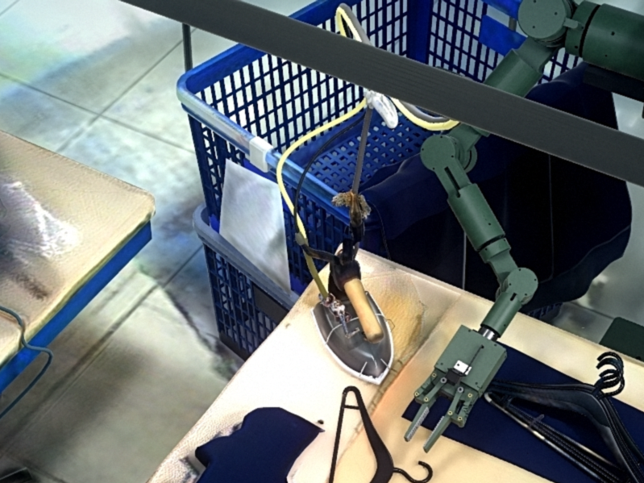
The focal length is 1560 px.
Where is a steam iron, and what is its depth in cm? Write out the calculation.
Pixel: (342, 326)
Edges: (328, 280), (383, 378)
Size in the image = √((383 - 328)² + (378 - 280)²) = 112 px
Real size ≈ 21.8 cm
Depth = focal length × real size / size in the image = 1560 × 21.8 / 112 = 303.6 cm
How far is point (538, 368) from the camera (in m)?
2.944
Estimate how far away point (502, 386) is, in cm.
288.1
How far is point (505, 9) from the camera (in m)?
3.758
